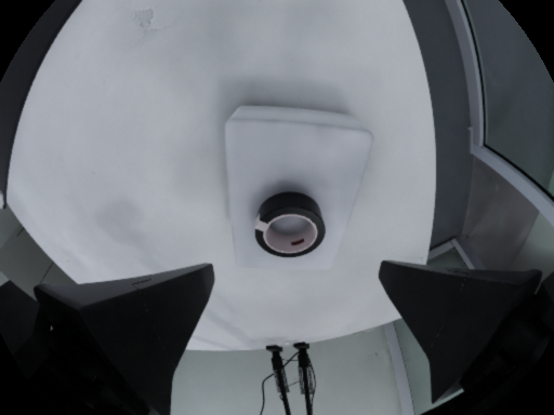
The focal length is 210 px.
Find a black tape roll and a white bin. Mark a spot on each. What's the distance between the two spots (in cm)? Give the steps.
Black tape roll: pixel (275, 209), depth ≈ 14.4 cm
White bin: pixel (314, 161), depth ≈ 14.3 cm
Difference across the image ≈ 4.3 cm
Depth difference = 14.4 - 14.3 = 0.1 cm
Total distance = √(difference across the image² + depth difference²) = √(4.3² + 0.1²) = 4.3 cm
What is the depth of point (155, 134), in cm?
17.9
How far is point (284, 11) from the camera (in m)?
0.116
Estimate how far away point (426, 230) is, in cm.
26.2
